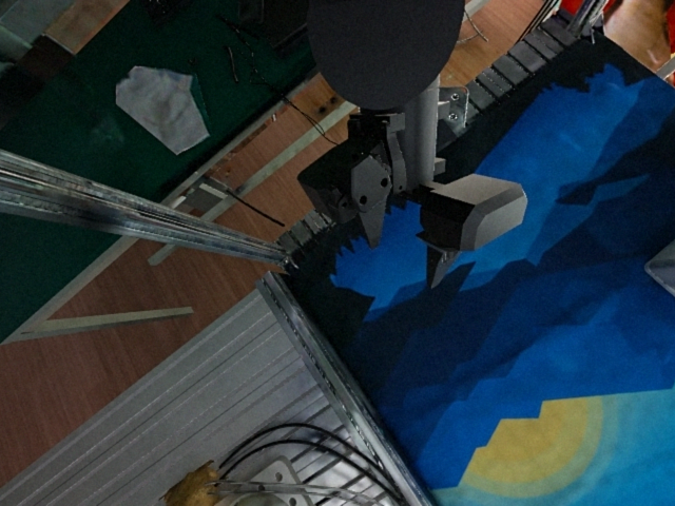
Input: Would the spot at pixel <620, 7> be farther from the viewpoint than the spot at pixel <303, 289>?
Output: yes
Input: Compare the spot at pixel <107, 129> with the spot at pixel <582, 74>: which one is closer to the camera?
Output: Of the spot at pixel <107, 129> and the spot at pixel <582, 74>, the shallower in depth is the spot at pixel <582, 74>.
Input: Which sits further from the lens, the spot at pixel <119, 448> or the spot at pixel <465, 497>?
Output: Looking at the spot at pixel <465, 497> and the spot at pixel <119, 448>, the one further back is the spot at pixel <119, 448>.
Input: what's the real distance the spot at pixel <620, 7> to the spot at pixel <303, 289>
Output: Taking depth into account, the spot at pixel <620, 7> and the spot at pixel <303, 289> are 1.919 m apart.
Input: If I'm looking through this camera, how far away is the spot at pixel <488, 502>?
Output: Relative to the camera, the spot at pixel <488, 502> sits at a depth of 0.456 m.
